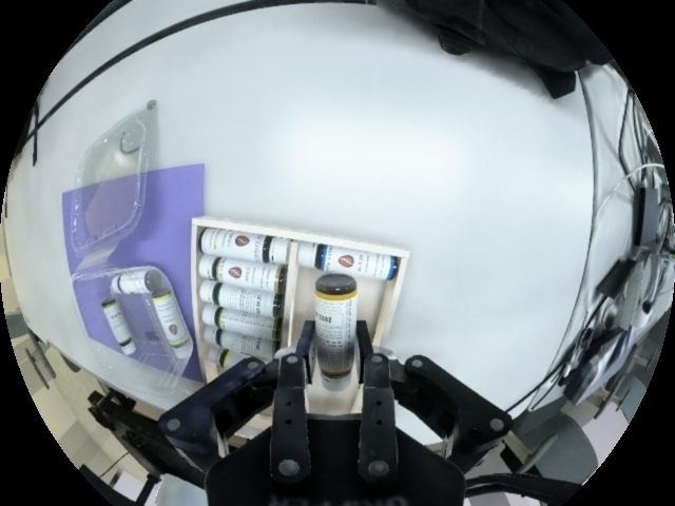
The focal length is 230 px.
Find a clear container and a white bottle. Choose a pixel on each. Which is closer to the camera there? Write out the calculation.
Clear container: pixel (103, 171), depth ≈ 16.0 cm
White bottle: pixel (340, 337), depth ≈ 12.2 cm
Depths: 12.2 < 16.0
Closer: white bottle
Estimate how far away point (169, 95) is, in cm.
16.2
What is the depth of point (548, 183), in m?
0.184
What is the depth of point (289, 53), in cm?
15.8
